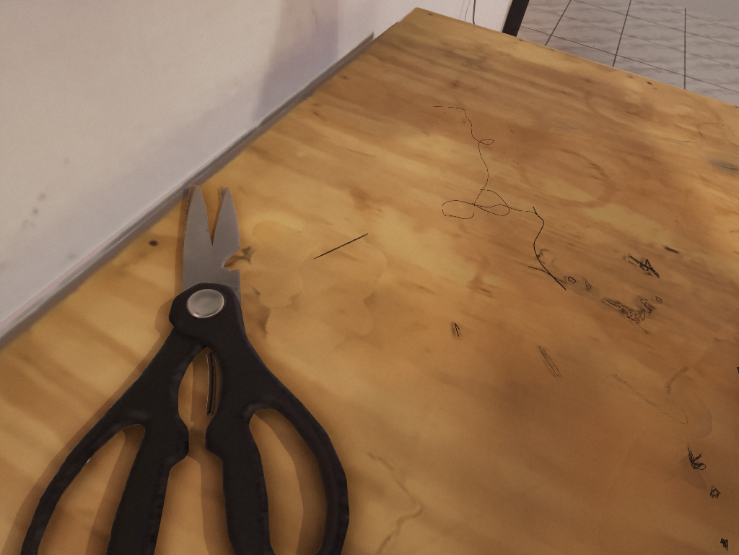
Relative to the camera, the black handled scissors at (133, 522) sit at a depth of 0.154 m.
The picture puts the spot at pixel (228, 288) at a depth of 0.223 m.
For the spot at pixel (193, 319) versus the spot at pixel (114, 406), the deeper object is the spot at pixel (193, 319).
